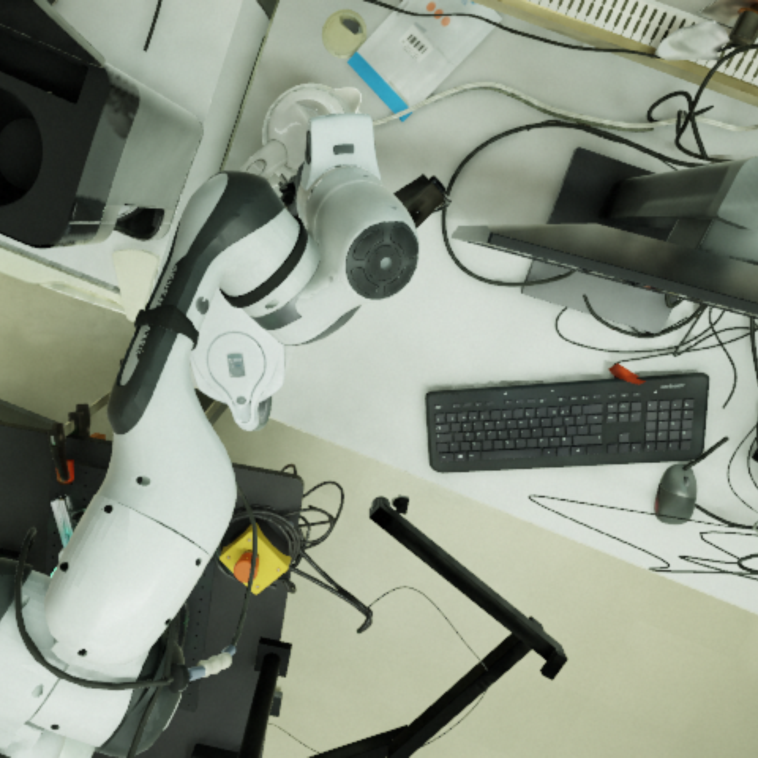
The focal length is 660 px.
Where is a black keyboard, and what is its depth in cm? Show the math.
Pixel: (457, 438)
Edge pixels: (426, 432), (707, 415)
Size in pixels = √((707 − 426)² + (432 − 415)²) = 282 px
Real size ≈ 46.0 cm
Distance = focal length × real size / size in pixels = 660 × 46.0 / 282 = 107.7 cm
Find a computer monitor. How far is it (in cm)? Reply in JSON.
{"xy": [640, 218], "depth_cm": 88.5}
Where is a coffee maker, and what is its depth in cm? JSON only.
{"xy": [3, 103], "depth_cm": 69.0}
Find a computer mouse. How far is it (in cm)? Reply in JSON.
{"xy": [675, 491], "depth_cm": 111.5}
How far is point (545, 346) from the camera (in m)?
1.119
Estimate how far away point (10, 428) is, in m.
1.157
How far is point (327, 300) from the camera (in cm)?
59.1
